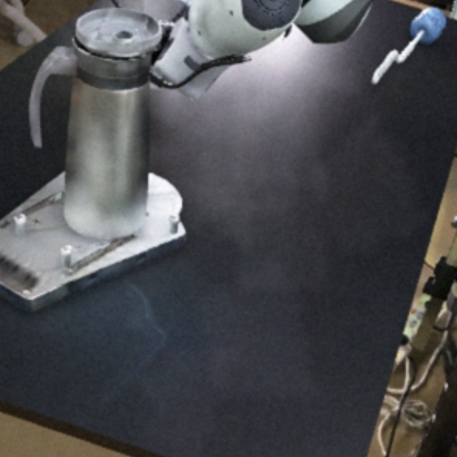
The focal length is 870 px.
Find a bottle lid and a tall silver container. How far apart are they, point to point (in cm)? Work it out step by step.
Bottle lid: pixel (141, 36), depth ≈ 93.1 cm
Tall silver container: pixel (113, 102), depth ≈ 91.3 cm
Gap in the image plane ≈ 7.8 cm
Depth gap = 93.1 − 91.3 = 1.8 cm
Distance = √(gap in the image plane² + depth gap²) = √(7.8² + 1.8²) = 8.0 cm
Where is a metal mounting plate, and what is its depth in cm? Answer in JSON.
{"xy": [36, 233], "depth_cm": 100.4}
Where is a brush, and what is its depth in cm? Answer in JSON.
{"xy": [434, 17], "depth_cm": 169.6}
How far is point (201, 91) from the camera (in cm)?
103.9
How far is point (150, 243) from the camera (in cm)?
103.4
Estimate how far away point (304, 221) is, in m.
1.169
